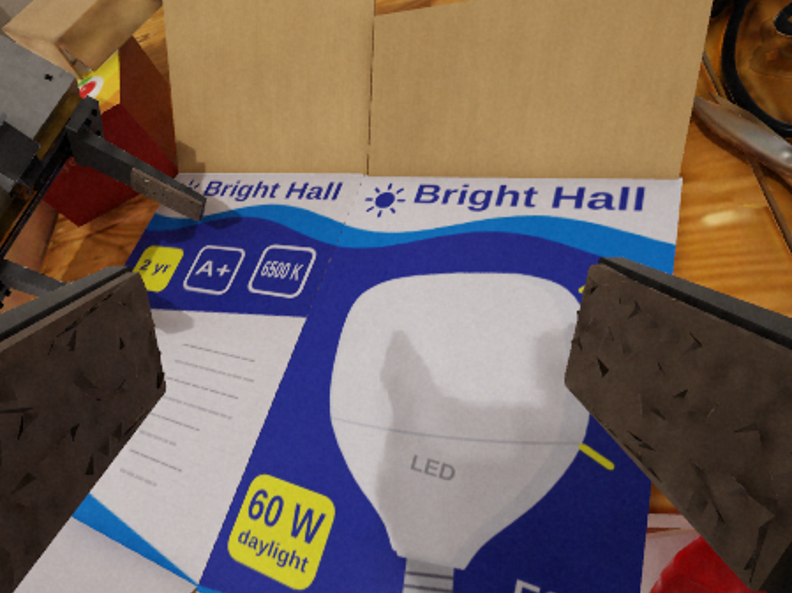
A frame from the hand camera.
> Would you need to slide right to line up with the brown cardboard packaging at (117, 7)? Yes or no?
No
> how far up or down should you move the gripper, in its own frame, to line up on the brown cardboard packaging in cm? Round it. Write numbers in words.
Fourteen centimetres up
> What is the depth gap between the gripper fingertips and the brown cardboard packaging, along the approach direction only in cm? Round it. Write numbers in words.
Thirty-five centimetres
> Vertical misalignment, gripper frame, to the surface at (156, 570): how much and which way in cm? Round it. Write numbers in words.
Seventeen centimetres down
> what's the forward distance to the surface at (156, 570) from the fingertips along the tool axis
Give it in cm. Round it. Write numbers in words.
Eight centimetres
